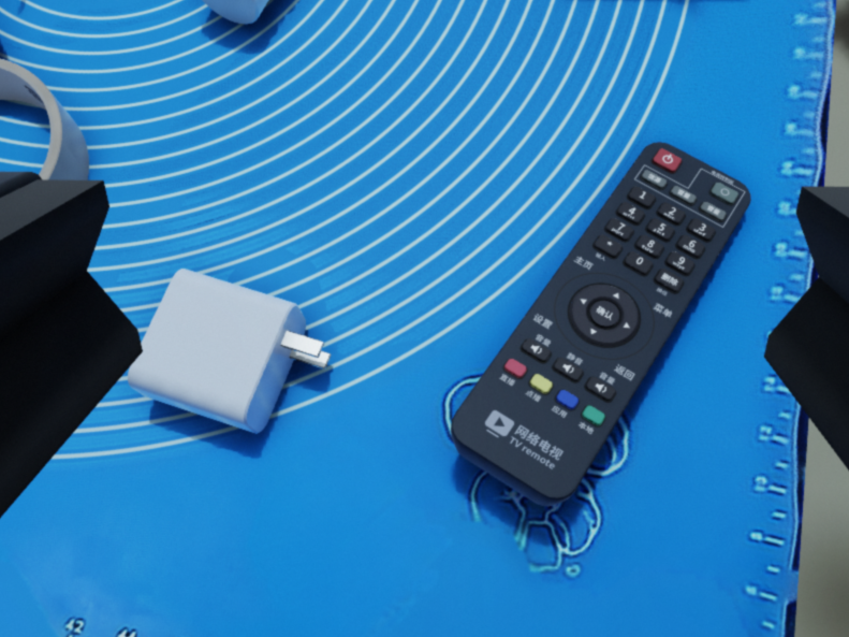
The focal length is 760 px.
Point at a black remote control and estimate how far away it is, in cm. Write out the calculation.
Position in the image: (542, 420)
Edge pixels: (545, 285), (657, 354)
Span in pixels = sqrt((657 - 545)**2 + (354 - 285)**2) = 132 px
True span ~ 4.7 cm
Distance from the camera = focal length * true span / span in pixels = 760 * 4.7 / 132 = 27.1 cm
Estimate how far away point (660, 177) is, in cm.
29.7
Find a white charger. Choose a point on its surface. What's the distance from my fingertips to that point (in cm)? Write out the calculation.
Where the fingertips would meet: pixel (455, 235), depth ~ 10.4 cm
White charger: pixel (200, 355), depth ~ 26.5 cm
Forward = object depth - fingertip depth = 26.5 - 10.4 = 16.1 cm
Right of the fingertips ~ -9.2 cm
Down from the fingertips ~ 0.7 cm
Straight-line distance = sqrt(forward**2 + right**2 + down**2) = sqrt(16.1**2 + (-9.2)**2 + 0.7**2) = 18.6 cm
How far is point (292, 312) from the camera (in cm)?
27.3
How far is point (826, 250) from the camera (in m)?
0.08
